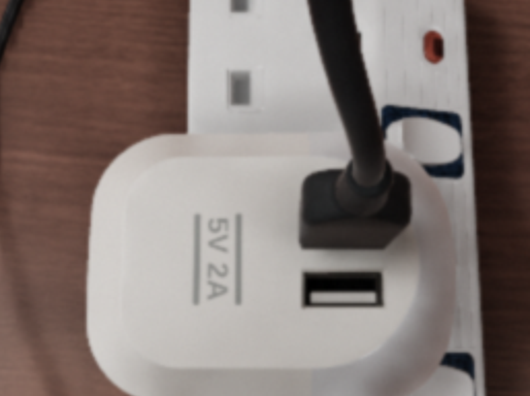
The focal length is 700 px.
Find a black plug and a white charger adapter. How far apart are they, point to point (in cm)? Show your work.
Black plug: pixel (341, 217), depth ~ 8.8 cm
White charger adapter: pixel (182, 300), depth ~ 11.5 cm
Gap across the image ~ 2.7 cm
Depth gap = 11.5 - 8.8 = 2.7 cm
Distance = sqrt(gap across the image**2 + depth gap**2) = sqrt(2.7**2 + 2.7**2) = 3.8 cm
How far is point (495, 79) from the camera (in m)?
0.183
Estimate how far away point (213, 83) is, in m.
0.158
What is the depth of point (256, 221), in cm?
11.7
